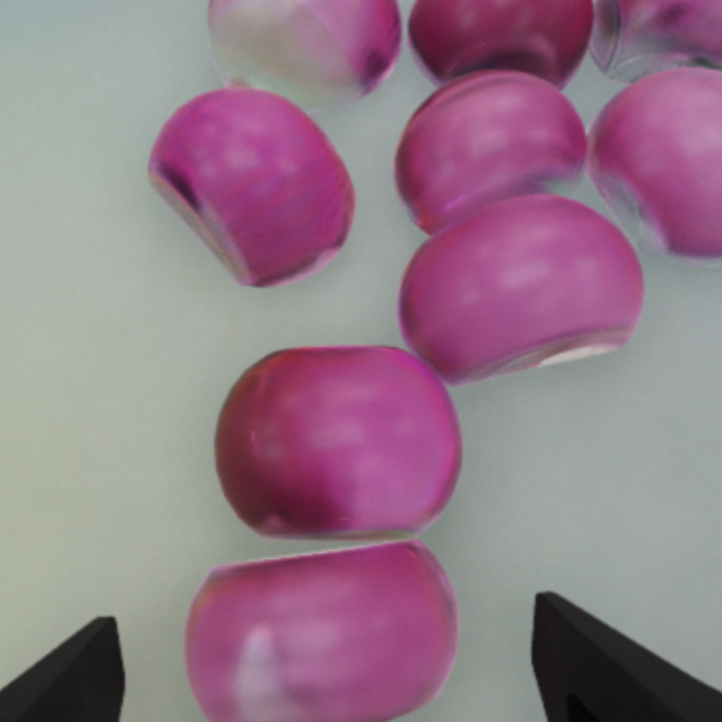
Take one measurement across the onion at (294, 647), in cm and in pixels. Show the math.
True size ≈ 4.8 cm
Opposite edges: (184, 662), (459, 626)
Size in the image = √((459 − 184)² + (662 − 626)²) = 277 px
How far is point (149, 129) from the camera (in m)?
0.160
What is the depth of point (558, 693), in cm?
9.7
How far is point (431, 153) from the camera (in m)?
0.143
